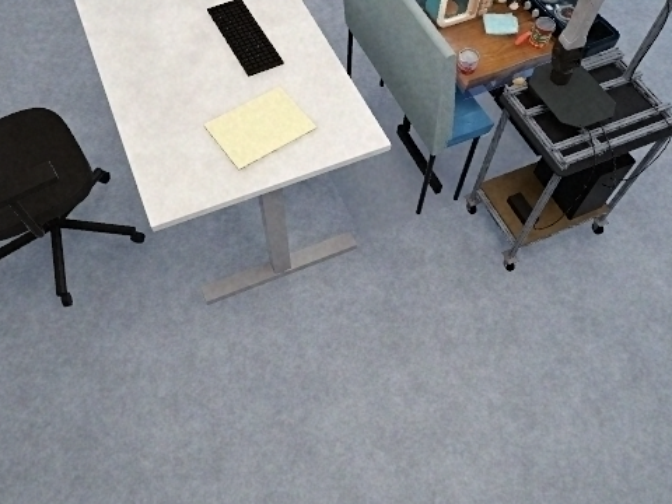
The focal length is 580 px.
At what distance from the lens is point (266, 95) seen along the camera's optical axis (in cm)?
184.4

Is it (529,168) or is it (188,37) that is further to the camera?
(529,168)

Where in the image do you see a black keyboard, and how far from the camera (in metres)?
[235, 17], 2.003 metres

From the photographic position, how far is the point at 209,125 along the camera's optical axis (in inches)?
70.15

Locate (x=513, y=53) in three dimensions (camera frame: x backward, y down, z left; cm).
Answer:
(-200.7, -68.8, -61.4)

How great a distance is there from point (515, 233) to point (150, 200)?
54.21 inches

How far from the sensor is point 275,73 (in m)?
1.903

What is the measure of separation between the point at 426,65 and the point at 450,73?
112 millimetres

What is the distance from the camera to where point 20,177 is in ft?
5.630

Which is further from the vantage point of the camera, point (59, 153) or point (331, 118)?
point (59, 153)

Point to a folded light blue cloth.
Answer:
[503,23]

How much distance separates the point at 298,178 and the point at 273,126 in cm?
20.1

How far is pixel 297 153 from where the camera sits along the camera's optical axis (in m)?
1.743

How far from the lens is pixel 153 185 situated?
167.8cm

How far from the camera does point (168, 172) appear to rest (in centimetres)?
170.1

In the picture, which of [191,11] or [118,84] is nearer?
[118,84]

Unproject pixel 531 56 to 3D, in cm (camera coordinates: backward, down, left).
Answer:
(-200.1, -67.6, -67.5)

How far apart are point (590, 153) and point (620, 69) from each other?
1.483ft

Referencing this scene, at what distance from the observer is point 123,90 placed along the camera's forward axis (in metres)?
1.857
